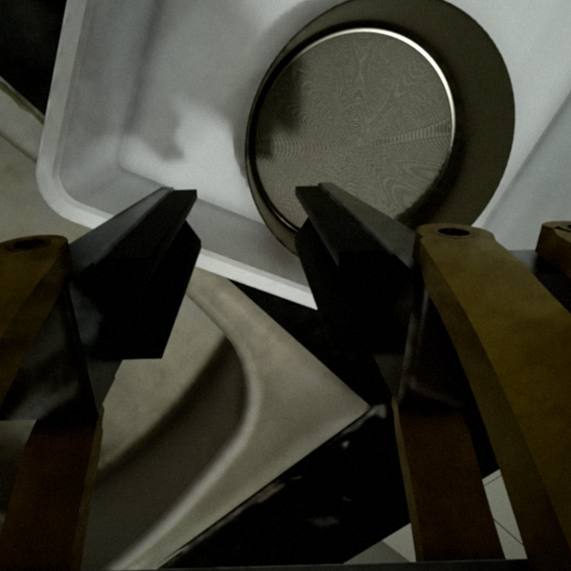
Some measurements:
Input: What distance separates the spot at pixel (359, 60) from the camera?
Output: 19.5 centimeters
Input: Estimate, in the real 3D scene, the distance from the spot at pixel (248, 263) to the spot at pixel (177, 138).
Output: 8.1 centimeters
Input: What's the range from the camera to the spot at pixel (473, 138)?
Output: 20.3 centimeters
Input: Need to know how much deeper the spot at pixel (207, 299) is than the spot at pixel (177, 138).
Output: 4.4 centimeters
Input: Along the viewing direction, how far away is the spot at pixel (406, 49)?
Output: 19.5 centimeters
